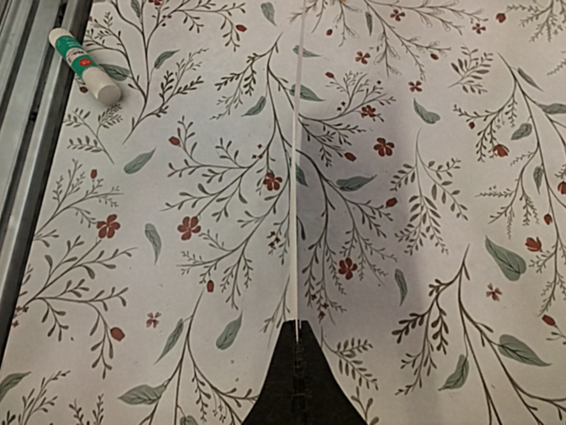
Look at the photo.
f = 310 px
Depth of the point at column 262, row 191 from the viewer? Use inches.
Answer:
About 9.6 inches.
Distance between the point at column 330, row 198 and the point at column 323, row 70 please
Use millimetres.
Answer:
roughly 124 millimetres
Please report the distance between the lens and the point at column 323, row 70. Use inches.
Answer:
The camera is 11.0 inches from the point at column 323, row 70.
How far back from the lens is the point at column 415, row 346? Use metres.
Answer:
That's 0.207 metres.
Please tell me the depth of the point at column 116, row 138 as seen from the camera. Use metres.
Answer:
The camera is 0.264 metres from the point at column 116, row 138.
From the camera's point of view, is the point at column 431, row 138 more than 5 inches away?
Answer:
Yes
